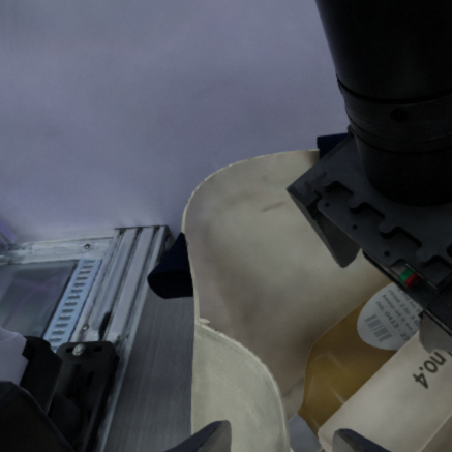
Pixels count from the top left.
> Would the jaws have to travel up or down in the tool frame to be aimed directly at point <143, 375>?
down
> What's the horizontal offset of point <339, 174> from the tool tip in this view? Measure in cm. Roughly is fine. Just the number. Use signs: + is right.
3
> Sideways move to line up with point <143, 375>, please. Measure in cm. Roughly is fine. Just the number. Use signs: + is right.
-16
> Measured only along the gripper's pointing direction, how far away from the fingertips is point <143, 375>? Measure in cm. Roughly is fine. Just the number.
24
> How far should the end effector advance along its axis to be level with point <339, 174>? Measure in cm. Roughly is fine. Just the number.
8
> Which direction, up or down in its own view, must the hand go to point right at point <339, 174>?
up
